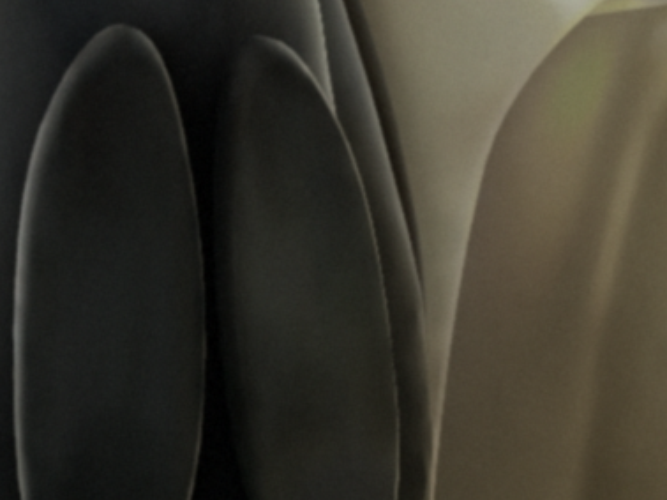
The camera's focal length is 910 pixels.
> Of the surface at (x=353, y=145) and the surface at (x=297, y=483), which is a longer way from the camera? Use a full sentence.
Between the surface at (x=353, y=145) and the surface at (x=297, y=483), the object deeper in the scene is the surface at (x=353, y=145).
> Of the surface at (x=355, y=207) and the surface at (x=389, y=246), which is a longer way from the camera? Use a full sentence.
Between the surface at (x=355, y=207) and the surface at (x=389, y=246), the object deeper in the scene is the surface at (x=389, y=246).
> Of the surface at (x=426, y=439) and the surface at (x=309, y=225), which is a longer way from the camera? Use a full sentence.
Between the surface at (x=426, y=439) and the surface at (x=309, y=225), the object deeper in the scene is the surface at (x=426, y=439).
